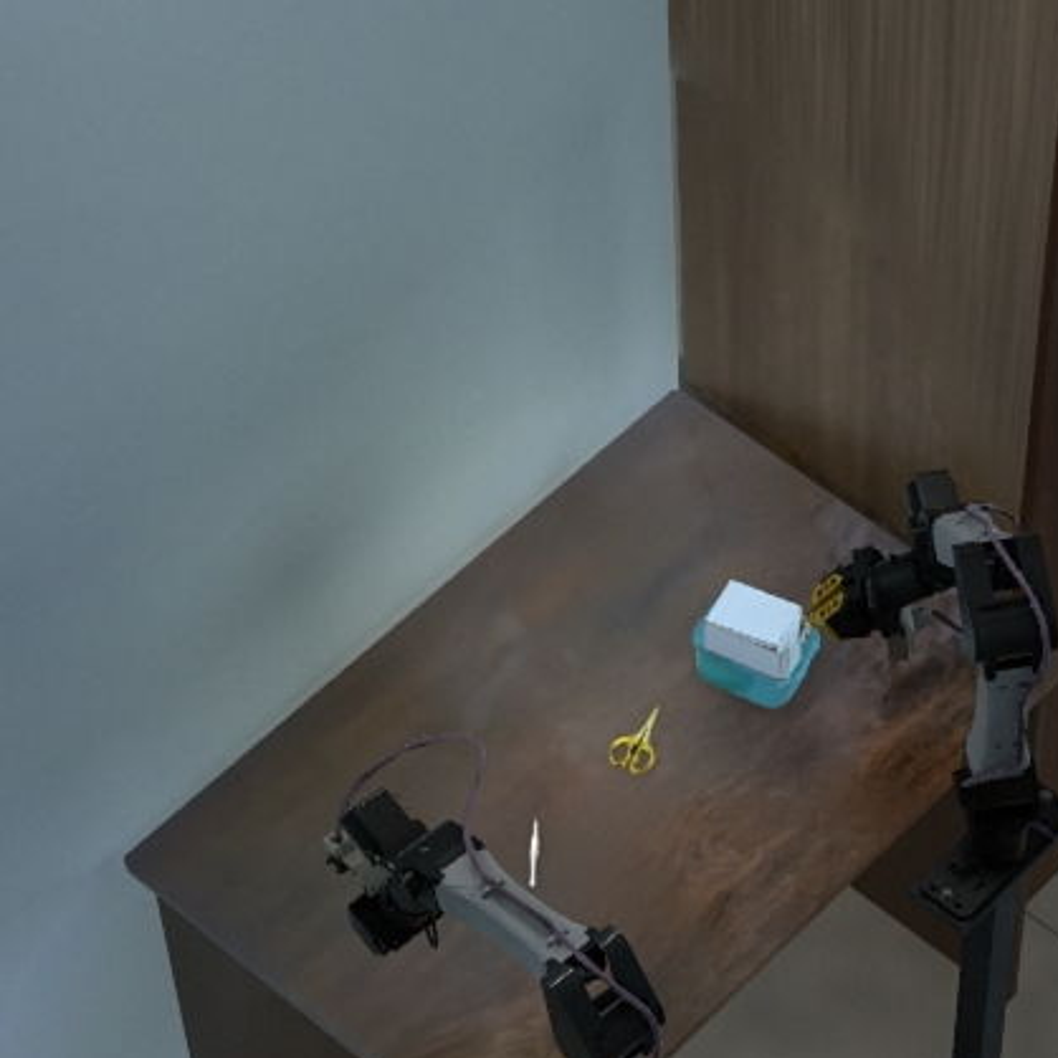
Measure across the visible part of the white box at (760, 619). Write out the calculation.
Physical size ≈ 8.3 cm
Endpoints: (743, 662), (770, 594)
Size in the image = sqrt((770 - 743)^2 + (662 - 594)^2) = 73 px
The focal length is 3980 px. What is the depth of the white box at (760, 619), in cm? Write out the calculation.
Depth = focal length * physical size / size in the image = 3980 * 8.3 / 73 = 452.5 cm
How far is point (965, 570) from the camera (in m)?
4.132
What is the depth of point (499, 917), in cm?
385.2
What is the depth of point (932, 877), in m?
4.403
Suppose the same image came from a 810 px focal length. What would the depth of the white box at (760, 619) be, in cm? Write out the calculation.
Depth = focal length * physical size / size in the image = 810 * 8.3 / 73 = 92.1 cm
